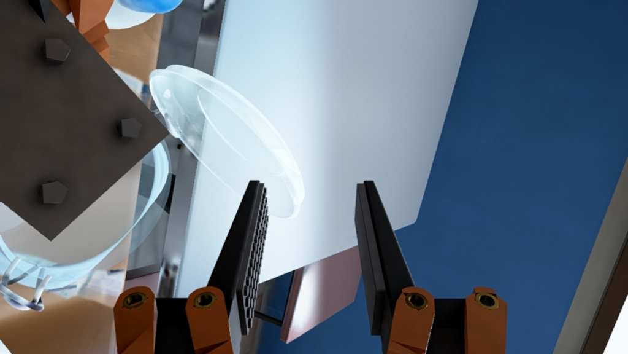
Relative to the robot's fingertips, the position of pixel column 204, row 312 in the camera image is lower.
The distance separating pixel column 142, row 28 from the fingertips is 217 millimeters.
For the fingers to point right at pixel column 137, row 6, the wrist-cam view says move up.
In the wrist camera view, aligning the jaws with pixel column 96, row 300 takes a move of 181 millimeters left and 161 millimeters down.
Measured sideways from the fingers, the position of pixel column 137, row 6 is 67 millimeters left.
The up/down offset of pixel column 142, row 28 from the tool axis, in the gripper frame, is 42 millimeters up.
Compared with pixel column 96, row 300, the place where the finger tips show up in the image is higher.
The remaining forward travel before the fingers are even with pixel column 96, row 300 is 94 millimeters.
